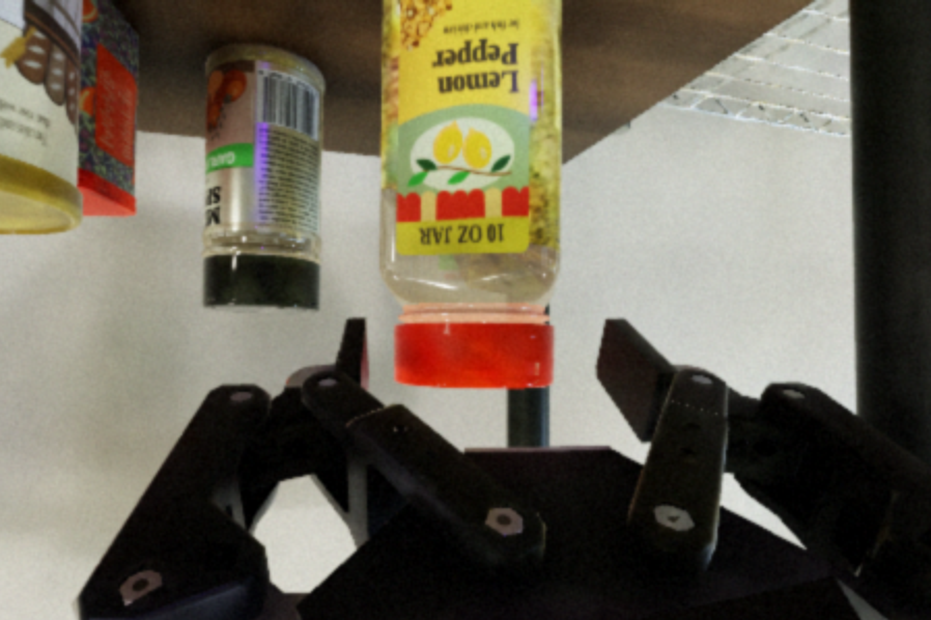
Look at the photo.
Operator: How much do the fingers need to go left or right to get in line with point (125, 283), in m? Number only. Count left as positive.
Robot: +0.249
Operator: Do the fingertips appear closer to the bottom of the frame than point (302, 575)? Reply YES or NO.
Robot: NO
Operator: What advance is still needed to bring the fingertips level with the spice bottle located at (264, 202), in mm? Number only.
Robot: 75
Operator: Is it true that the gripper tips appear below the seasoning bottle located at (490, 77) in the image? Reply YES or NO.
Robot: YES
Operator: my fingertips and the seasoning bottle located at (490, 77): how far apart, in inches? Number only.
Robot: 3.1
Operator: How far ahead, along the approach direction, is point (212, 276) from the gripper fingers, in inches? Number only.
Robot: 2.5
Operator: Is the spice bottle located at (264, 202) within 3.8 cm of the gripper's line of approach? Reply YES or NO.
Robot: NO
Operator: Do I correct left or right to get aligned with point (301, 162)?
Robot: left
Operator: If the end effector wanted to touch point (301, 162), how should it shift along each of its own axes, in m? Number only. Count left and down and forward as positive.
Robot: [+0.071, -0.046, +0.092]
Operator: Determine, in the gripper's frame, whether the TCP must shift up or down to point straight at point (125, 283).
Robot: down
